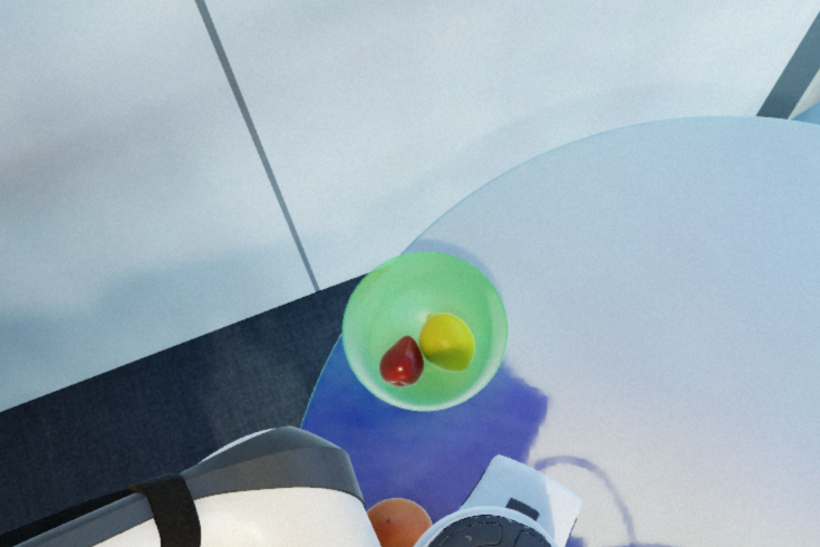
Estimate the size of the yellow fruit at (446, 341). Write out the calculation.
Physical span ≈ 5.6 cm
Endpoints: (446, 312), (446, 371)
Span in the image = 371 - 312 = 59 px
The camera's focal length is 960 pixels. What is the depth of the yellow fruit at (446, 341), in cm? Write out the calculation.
Distance from the camera = focal length * physical span / span in the image = 960 * 5.6 / 59 = 91.1 cm
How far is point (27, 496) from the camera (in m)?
1.986
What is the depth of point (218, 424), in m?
2.021
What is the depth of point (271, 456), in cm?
47.8
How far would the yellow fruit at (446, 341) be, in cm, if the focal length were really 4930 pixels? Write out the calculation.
Distance from the camera = focal length * physical span / span in the image = 4930 * 5.6 / 59 = 467.9 cm
